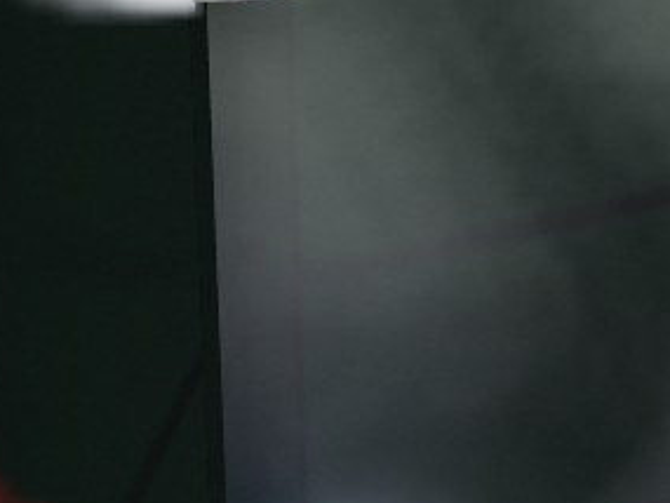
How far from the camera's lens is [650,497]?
34.6 cm

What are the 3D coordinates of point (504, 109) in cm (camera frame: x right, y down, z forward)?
(2.5, -2.1, 30.8)

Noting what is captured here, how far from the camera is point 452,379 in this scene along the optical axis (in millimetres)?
309

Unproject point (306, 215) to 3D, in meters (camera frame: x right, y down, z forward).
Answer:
(-0.004, -0.005, 0.284)

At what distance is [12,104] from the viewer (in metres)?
0.147

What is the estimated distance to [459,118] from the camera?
0.991 ft

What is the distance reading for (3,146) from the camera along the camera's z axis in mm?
144

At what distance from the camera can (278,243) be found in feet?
0.923

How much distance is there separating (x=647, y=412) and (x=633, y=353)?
1.1cm

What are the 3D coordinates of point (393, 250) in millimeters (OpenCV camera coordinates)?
(8, 0, 297)

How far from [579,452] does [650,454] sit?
0.018 m

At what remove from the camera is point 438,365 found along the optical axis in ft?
1.004

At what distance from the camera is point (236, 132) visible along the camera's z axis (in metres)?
0.274

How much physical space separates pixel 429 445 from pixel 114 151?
0.130 m

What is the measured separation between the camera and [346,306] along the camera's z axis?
0.292 m
